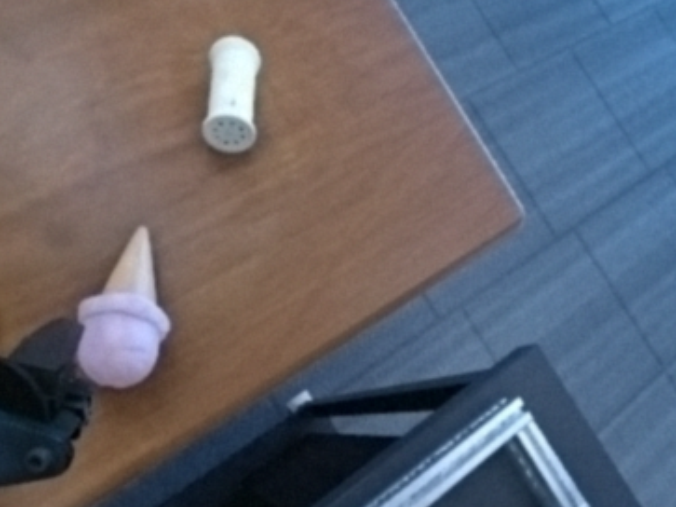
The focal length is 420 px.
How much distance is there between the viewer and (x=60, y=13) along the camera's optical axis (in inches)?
9.97

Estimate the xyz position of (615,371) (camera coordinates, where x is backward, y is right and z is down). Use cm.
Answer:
(-133.7, 76.1, 38.4)

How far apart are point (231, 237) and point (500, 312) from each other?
1131 millimetres

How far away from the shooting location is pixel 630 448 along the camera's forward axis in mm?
1254

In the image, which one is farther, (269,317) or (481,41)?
(481,41)

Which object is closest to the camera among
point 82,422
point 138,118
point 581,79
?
point 82,422

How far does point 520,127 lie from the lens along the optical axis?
60.99 inches

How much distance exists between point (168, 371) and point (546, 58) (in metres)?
1.783

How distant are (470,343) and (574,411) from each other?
818 millimetres

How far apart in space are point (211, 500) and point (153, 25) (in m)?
0.674

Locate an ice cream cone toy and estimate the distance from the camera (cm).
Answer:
[127, 358], 15.7 cm

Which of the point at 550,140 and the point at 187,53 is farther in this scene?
the point at 550,140

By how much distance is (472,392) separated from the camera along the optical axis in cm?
33.8

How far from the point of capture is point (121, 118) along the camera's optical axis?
0.798 feet

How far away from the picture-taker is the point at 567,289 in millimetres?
1379

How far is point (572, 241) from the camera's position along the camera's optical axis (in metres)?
1.461

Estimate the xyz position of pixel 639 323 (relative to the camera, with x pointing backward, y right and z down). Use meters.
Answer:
(-1.449, 0.861, 0.262)

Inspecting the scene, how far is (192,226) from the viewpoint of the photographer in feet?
0.770

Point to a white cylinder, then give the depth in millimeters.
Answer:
[226, 53], 257 millimeters
